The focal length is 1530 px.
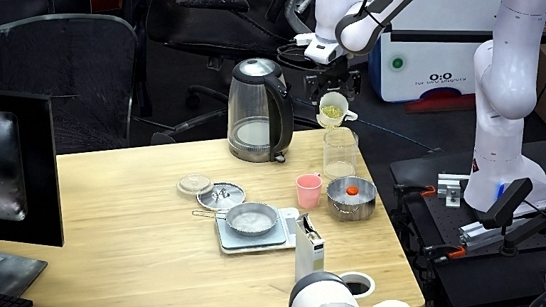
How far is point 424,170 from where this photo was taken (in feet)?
12.892

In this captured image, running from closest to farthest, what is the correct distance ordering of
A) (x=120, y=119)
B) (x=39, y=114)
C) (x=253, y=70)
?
(x=39, y=114), (x=253, y=70), (x=120, y=119)

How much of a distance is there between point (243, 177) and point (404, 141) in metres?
1.616

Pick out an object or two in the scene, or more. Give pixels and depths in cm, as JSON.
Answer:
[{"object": "steel pot", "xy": [347, 212], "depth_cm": 357.6}, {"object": "pink mug", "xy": [310, 198], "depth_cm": 364.2}, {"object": "clear lid", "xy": [185, 184], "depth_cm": 370.2}, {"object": "carton box", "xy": [315, 246], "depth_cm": 327.2}, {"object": "white mug", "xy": [331, 96], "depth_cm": 380.8}, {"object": "kettle", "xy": [263, 127], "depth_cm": 377.9}]

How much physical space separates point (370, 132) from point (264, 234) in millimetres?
1887

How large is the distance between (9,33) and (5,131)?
920 millimetres

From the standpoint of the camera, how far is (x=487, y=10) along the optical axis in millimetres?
5452

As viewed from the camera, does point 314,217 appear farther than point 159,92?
No

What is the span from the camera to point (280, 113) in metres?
3.716

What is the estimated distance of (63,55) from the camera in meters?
4.130

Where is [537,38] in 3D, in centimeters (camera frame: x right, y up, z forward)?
(59.6, 25.8, 343.6)

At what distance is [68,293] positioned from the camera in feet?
11.123

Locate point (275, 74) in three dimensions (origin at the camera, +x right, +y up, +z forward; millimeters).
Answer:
(6, 193, 3750)

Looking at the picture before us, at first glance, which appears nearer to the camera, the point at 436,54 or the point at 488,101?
the point at 488,101

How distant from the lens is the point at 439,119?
17.805ft

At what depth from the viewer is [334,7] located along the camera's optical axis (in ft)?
11.812

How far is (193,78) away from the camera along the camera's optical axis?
223.30 inches

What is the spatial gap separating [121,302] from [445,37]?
111.0 centimetres
